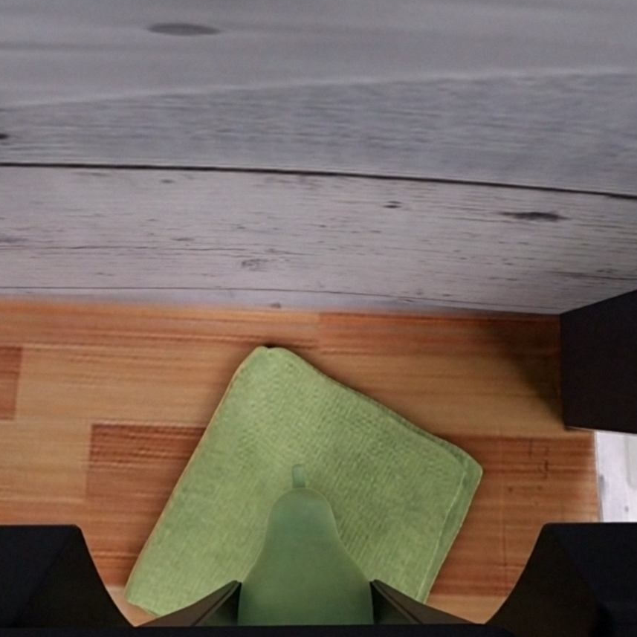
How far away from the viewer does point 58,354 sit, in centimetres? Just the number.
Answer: 20.4
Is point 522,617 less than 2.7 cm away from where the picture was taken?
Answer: no
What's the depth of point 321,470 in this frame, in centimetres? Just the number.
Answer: 19.2
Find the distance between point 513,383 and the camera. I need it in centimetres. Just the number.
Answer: 20.8
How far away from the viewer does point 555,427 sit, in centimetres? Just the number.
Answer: 20.6
